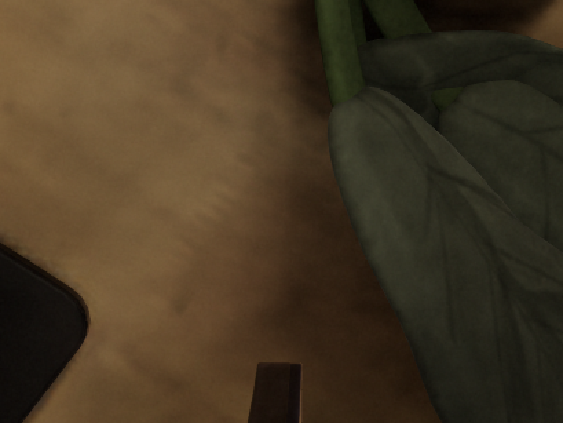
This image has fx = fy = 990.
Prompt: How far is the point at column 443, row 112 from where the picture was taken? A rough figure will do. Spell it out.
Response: Nineteen centimetres.

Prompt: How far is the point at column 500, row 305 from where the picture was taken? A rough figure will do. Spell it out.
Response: Seventeen centimetres.

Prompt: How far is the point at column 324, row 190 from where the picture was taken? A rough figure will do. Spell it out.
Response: Twenty-two centimetres.

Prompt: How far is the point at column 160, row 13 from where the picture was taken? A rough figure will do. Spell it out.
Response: Twenty-one centimetres.

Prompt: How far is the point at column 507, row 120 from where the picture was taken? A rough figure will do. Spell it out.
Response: Twenty centimetres.

